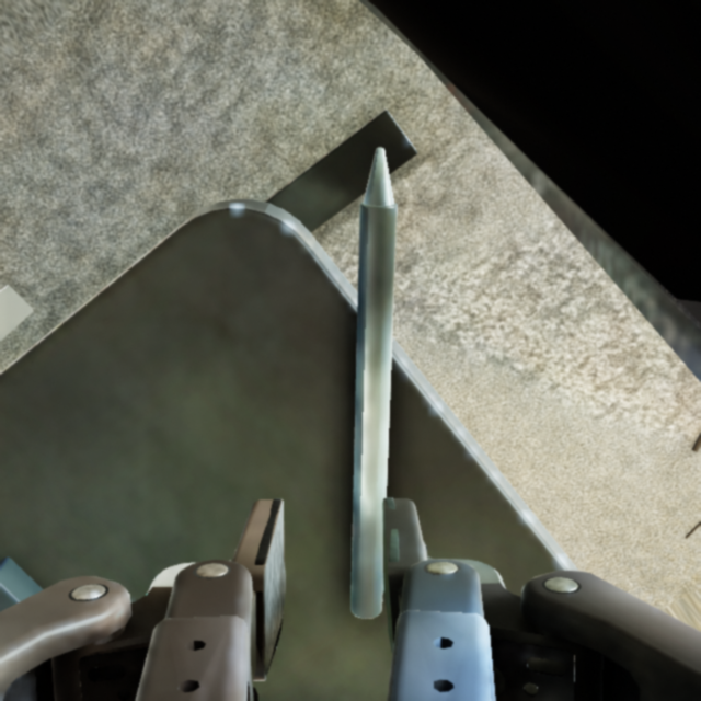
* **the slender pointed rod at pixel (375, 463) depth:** 24.4 cm
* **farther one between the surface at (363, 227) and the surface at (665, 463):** The surface at (665, 463)
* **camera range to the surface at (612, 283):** 109.1 cm
